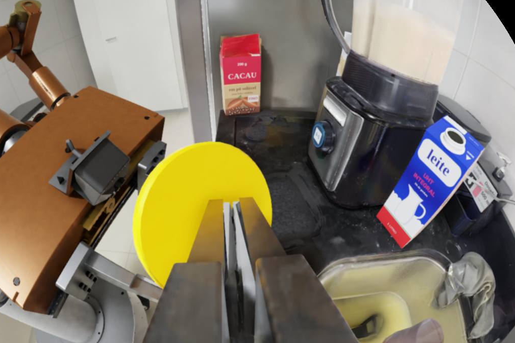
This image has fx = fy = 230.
<question>Where is the grey dishcloth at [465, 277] vertically relative to where my hand is pointing, in the wrist camera image?</question>
<answer>16.0 cm down</answer>
<question>Project the fingertip-to-clear blender jar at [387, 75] vector onto the approach axis: how long is it?</question>
<answer>16.1 cm</answer>
<question>Operator question: is the clear blender jar to the gripper's left in this view? (Y/N)</question>
<answer>N</answer>
<question>The gripper must shift which way to line up with the grey dishcloth, left or right?</question>
<answer>Right</answer>
<question>Fingertips to the surface at [434, 258], what's the distance?</question>
<answer>43.3 cm</answer>
